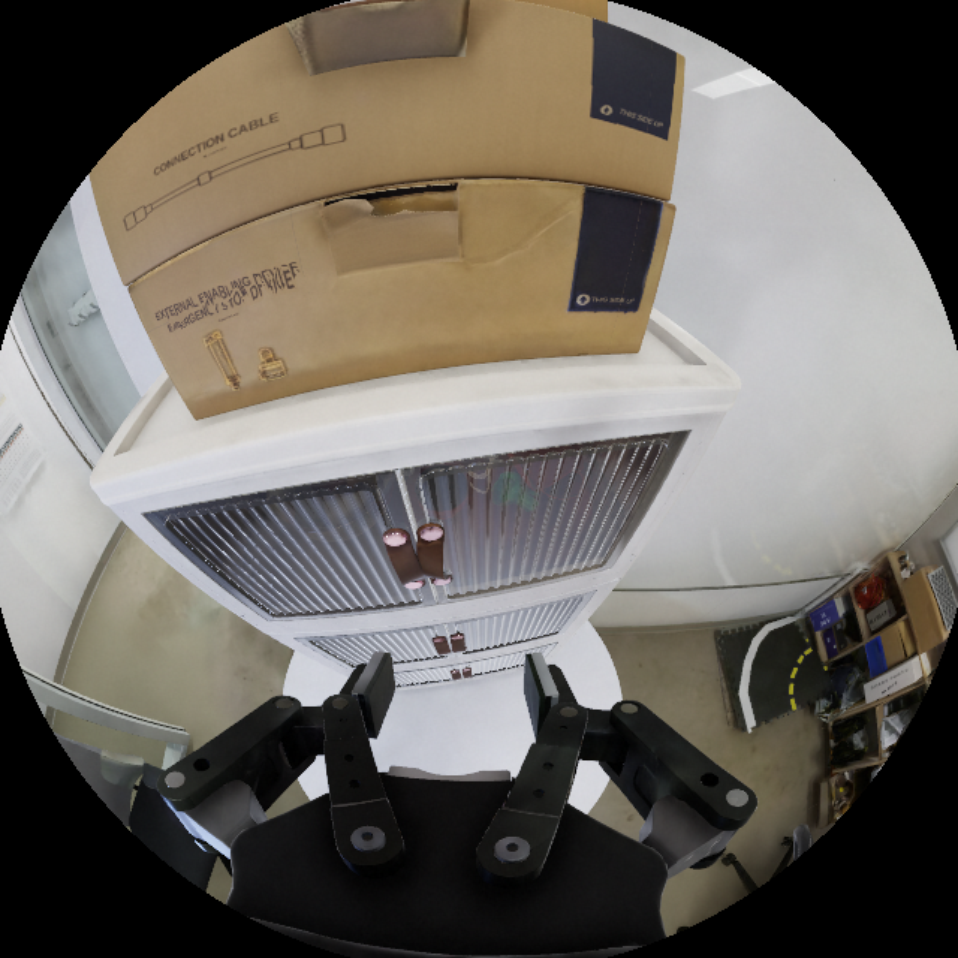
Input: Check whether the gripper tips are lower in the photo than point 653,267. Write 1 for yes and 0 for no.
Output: 1
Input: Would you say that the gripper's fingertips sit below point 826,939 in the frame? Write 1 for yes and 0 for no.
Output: 0
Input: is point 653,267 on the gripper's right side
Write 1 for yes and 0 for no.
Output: 1
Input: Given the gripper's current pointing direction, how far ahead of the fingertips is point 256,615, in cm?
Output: 15.9
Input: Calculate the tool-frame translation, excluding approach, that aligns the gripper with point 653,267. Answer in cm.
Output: right 11.4, then up 21.0
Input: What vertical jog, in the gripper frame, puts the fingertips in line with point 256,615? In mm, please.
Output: down 64
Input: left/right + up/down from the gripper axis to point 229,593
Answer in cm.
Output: left 22.7, then down 2.6
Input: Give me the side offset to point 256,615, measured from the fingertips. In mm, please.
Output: left 231
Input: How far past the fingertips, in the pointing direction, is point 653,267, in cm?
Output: 2.4
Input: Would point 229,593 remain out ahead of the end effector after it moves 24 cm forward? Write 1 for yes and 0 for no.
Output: 0
